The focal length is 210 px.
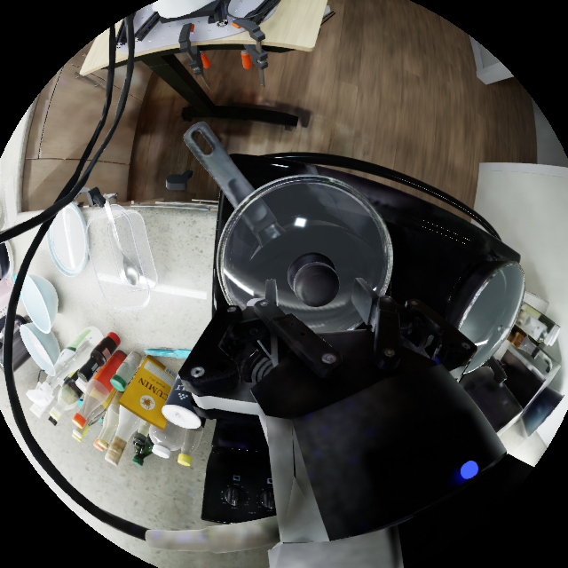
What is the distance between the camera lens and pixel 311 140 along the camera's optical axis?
39.30 inches

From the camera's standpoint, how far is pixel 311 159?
32.1 centimetres

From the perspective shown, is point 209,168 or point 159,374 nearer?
point 209,168

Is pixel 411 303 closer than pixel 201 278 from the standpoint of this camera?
Yes

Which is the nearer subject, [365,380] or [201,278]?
[365,380]

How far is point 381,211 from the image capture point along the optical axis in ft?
0.974

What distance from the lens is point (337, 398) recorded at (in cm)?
6.6

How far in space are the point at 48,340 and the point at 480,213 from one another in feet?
8.128

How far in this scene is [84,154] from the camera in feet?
0.235

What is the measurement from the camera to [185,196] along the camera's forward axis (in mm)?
1086

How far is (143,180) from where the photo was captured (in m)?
1.018

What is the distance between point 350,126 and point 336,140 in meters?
0.134

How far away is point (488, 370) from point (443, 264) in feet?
2.149

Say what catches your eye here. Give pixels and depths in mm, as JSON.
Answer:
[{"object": "metal spoon", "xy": [130, 267], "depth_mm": 354}, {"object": "light blue bowl", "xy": [51, 342], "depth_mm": 388}, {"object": "yellow food packet", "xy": [151, 387], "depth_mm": 383}]

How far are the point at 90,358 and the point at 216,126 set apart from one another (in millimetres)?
1225

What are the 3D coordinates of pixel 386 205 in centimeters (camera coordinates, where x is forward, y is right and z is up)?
(28.6, 15.7, 12.0)

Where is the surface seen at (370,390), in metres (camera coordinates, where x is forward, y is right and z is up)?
(0.044, 0.021, -0.025)

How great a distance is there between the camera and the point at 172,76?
1.370 feet
